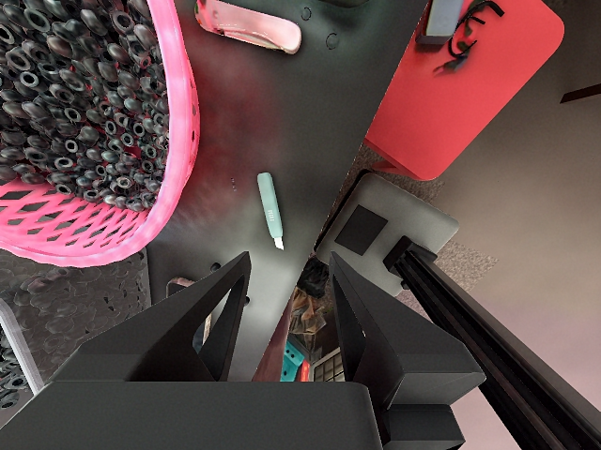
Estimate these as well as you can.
Q1. Work out how far the pink basket seen at (185, 118) is from the camera's viewpoint. Answer in millimetres.
A1. 117 millimeters

Q2. How far would I have to move to get from pixel (161, 75) to the mint green utility knife seen at (274, 217) in a straight line? Answer in millimetres.
A2. 154 millimeters

Q3. How much more distant from the viewpoint is pixel (70, 75) than pixel (161, 75)? Answer in millimetres.
A3. 45 millimeters

Q4. Would you say pixel (352, 236) sits under 370 millimeters away from the camera?
A4. no

Q5. Next, the distance between the pink basket seen at (185, 118) and pixel (70, 75). Answer in millimetres.
A5. 178 millimeters

Q6. Need depth of the mint green utility knife seen at (274, 217) from the camera. Answer in millimetres.
A6. 227 millimeters

Q7. Quick one: pixel (360, 22) or pixel (448, 301), which is farther out from the camera?
A7. pixel (448, 301)

Q8. What distance separates pixel (286, 210) from the camera? Answer in millimetres.
A8. 235 millimeters

